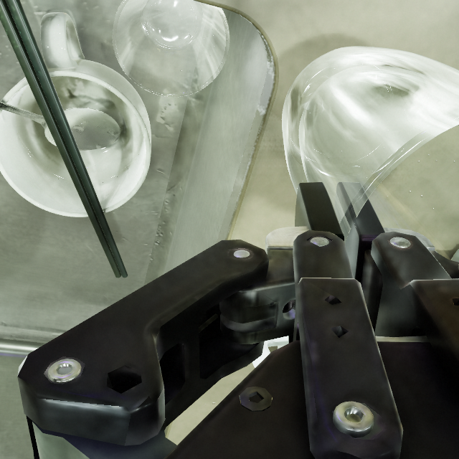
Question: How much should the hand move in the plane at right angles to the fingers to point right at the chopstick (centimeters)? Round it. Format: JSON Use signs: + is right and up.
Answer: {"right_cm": -17, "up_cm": 4}

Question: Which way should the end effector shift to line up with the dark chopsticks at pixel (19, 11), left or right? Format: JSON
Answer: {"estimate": "left"}

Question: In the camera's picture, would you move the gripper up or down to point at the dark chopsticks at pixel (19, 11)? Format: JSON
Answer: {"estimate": "up"}

